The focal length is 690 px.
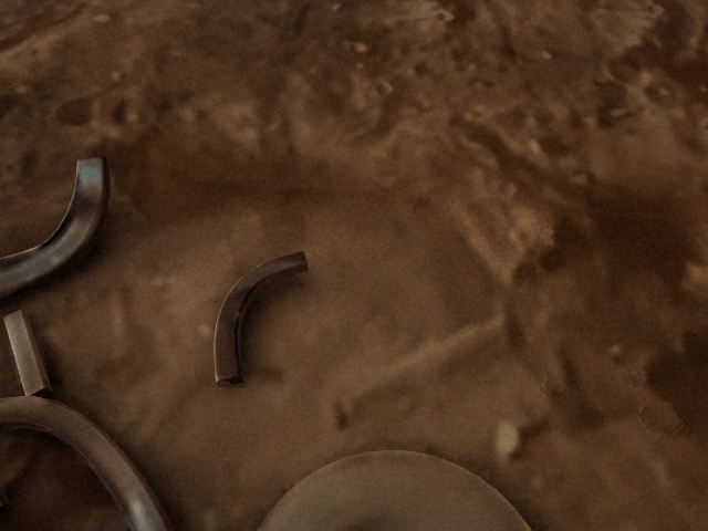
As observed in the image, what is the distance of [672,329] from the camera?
279 millimetres

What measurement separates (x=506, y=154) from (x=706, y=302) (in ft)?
0.363

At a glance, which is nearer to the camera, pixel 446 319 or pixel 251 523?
pixel 251 523

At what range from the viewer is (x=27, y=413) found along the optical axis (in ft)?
0.778

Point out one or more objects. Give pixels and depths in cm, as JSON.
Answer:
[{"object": "curved bar", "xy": [230, 341], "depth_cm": 25.1}]

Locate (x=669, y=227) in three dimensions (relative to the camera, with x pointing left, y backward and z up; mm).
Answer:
(-142, -308, 17)

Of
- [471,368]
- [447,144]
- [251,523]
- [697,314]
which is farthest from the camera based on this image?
[447,144]

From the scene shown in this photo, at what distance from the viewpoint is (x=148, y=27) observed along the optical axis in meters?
0.376

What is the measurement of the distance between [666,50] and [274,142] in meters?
0.210

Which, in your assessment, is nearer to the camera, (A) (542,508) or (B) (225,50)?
(A) (542,508)

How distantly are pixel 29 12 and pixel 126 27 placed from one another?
6.0 cm

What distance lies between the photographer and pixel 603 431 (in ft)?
0.798

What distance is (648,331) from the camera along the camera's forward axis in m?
0.278

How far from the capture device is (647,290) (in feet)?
0.950

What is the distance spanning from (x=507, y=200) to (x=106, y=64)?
0.712 feet

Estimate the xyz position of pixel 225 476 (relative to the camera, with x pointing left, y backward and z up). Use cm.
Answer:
(4.3, -22.7, -7.0)

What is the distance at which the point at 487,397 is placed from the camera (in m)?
0.250

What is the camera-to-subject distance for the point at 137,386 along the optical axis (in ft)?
0.820
